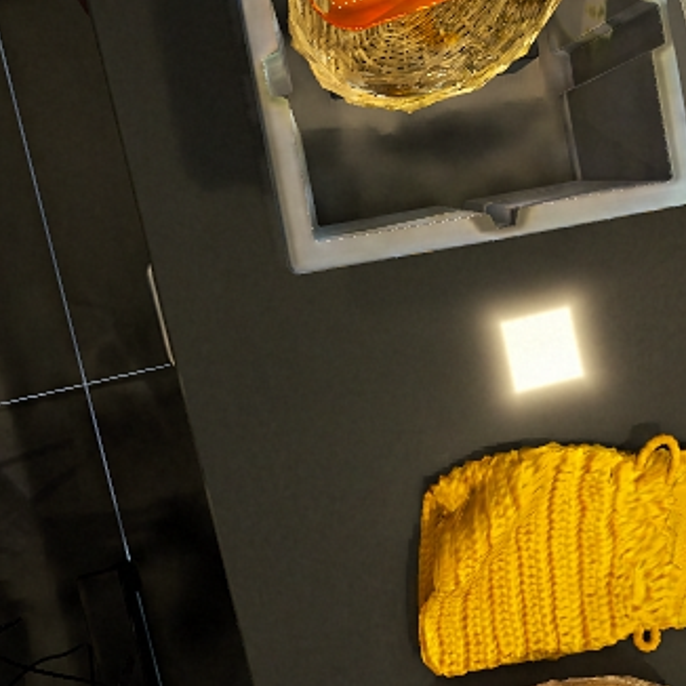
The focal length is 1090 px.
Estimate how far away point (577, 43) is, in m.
0.83
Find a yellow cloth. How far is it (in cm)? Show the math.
Pixel: (615, 546)
Endpoints: (566, 446), (592, 649)
Size in pixels = sqrt((592 - 566)^2 + (649 - 446)^2) = 205 px
Actual size: about 16.7 cm
Distance = focal length * actual size / size in pixels = 1090 * 16.7 / 205 = 88.8 cm
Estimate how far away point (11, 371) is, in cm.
165.3
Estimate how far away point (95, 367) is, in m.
1.68
